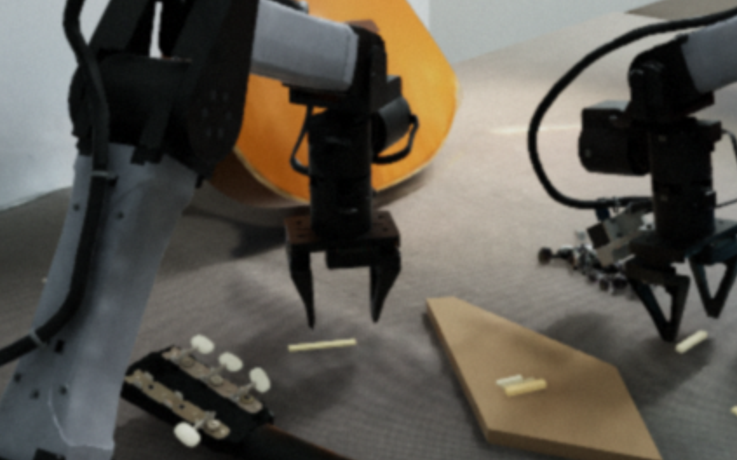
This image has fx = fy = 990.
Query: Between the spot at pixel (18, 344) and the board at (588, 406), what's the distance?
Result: about 49.7 centimeters
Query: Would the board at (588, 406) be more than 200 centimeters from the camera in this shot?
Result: no
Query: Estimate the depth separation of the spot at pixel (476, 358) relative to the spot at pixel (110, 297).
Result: about 34.8 centimeters
